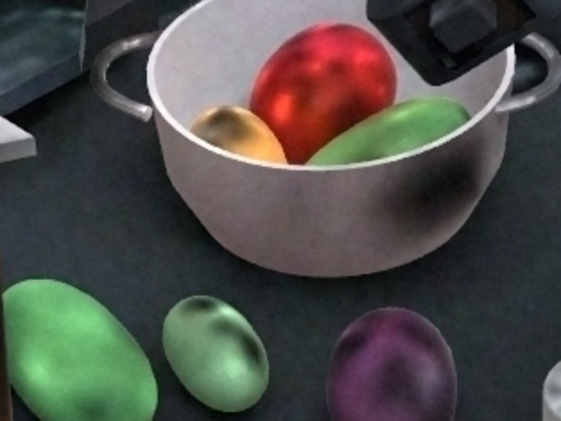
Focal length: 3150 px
A straight line from the green vegetable at (119, 396) to point (250, 206) would be nine centimetres long.
The green vegetable at (119, 396) has a depth from the camera of ninety-seven centimetres.
The distance from the camera to point (445, 119) comes out to one hundred six centimetres.
The distance from the camera to point (509, 63) is one hundred five centimetres.
The distance from the camera to point (371, 353) is ninety-six centimetres.
Looking through the camera, point (257, 97) is about one hundred seven centimetres away.
